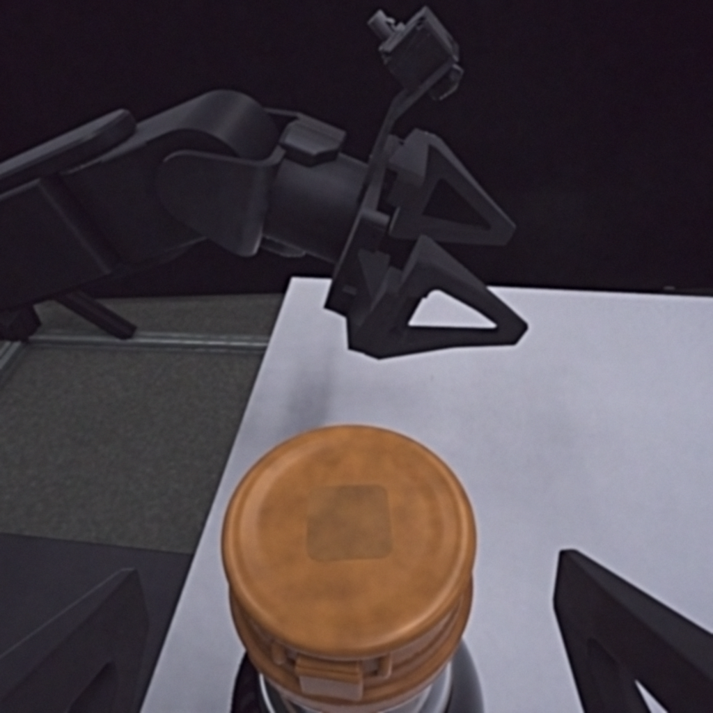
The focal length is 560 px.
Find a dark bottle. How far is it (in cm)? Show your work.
Pixel: (358, 545)
Edges: (225, 577), (474, 565)
Span in pixels = √((474 - 225)² + (577 - 565)²) = 249 px
True span ≈ 3.6 cm
Depth = focal length · true span / span in pixels = 560 · 3.6 / 249 = 8.1 cm
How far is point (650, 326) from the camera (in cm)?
49.1
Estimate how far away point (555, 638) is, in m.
0.300
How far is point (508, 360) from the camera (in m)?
0.461
